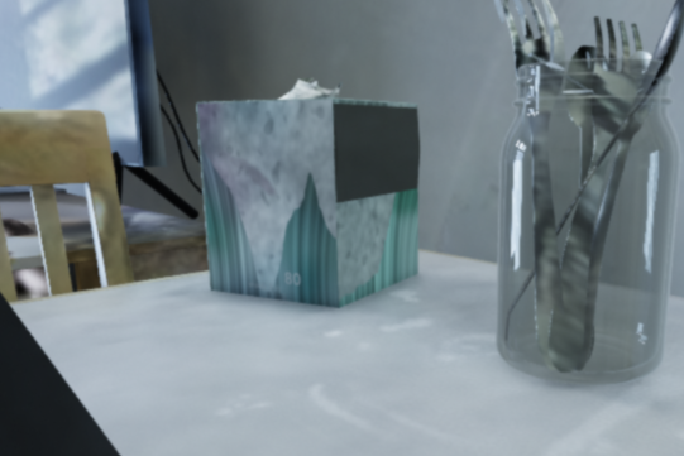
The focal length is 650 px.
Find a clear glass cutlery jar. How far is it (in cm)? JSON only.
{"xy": [575, 327], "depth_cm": 27.4}
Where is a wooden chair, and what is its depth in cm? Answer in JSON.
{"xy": [60, 154], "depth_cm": 81.6}
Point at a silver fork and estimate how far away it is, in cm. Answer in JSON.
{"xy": [545, 46], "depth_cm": 30.7}
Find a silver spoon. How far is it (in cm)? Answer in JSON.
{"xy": [666, 43], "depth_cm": 27.7}
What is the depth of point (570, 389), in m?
0.28
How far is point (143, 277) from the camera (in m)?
0.99
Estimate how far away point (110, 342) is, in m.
0.35
